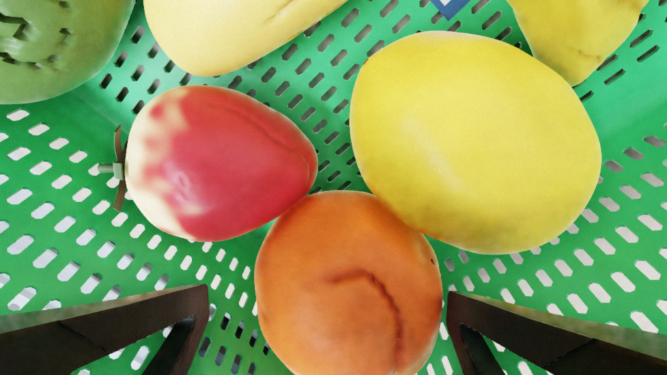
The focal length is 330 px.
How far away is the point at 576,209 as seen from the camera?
0.289 ft

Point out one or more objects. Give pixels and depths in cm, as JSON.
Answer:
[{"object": "red fruit", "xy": [264, 162], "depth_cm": 9.8}, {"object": "yellow fake lemon", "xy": [425, 109], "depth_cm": 7.9}]

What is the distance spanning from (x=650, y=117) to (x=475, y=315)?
0.348ft

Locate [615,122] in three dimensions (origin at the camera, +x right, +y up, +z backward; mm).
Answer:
(112, 26, -130)

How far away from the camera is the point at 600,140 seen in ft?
0.430

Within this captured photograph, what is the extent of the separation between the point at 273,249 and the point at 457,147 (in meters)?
0.063

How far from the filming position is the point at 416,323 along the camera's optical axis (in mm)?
98

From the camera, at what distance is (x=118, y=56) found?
123 millimetres

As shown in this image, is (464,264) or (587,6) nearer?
(587,6)

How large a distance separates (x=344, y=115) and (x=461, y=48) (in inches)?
2.31

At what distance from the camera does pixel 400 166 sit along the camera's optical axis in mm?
86

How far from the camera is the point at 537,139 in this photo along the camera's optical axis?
0.078 meters

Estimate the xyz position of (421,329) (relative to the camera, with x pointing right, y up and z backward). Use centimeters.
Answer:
(2.6, -4.3, -9.9)

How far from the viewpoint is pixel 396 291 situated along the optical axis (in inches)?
3.79

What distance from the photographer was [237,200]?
9.7 centimetres

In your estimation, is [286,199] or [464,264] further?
[464,264]

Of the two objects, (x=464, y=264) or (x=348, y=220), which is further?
(x=464, y=264)

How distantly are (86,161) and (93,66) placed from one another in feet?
0.150
